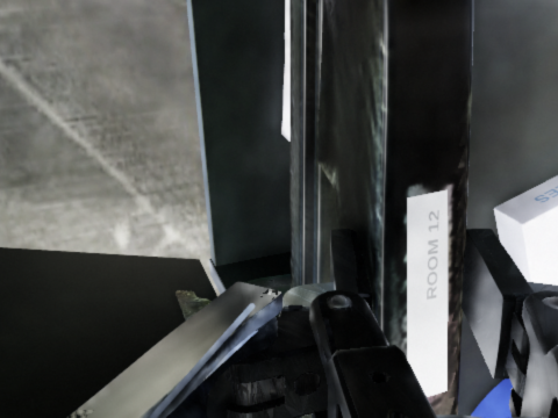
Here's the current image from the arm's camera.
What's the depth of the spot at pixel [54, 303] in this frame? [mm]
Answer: Roughly 516 mm.
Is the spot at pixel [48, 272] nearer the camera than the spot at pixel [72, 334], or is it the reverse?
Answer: The spot at pixel [72, 334].
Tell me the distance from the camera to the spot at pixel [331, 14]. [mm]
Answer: Roughly 162 mm.
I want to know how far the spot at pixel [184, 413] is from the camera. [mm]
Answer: Roughly 98 mm.
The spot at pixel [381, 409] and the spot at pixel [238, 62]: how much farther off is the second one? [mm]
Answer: Roughly 477 mm.
